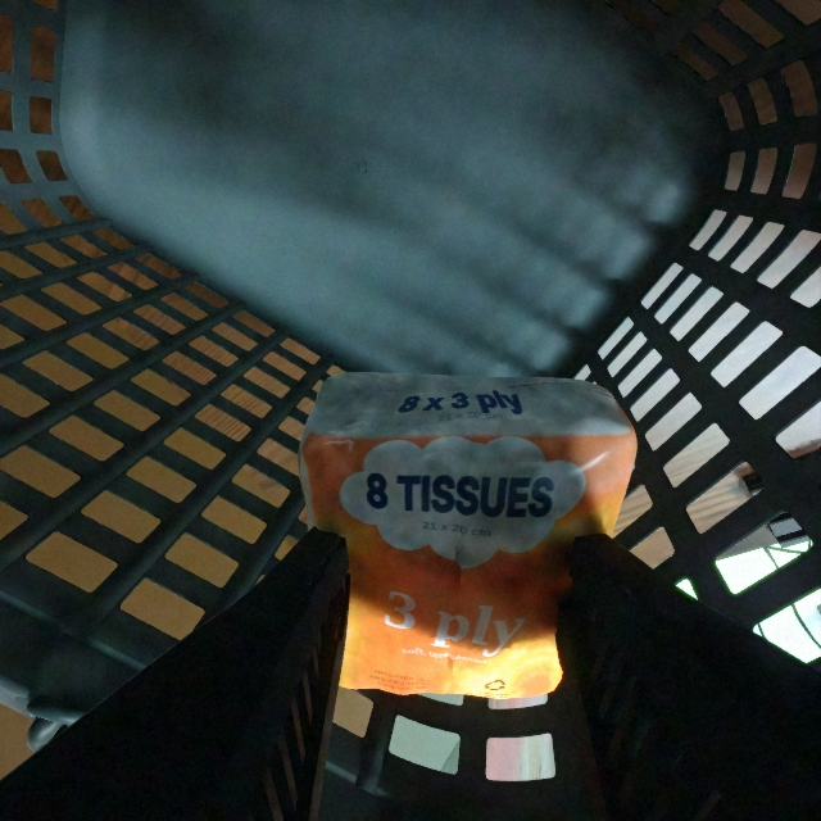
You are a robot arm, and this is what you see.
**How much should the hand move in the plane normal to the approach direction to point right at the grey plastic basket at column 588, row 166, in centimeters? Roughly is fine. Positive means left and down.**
(-8, -7)

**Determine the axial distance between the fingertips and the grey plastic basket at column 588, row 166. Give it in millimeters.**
213

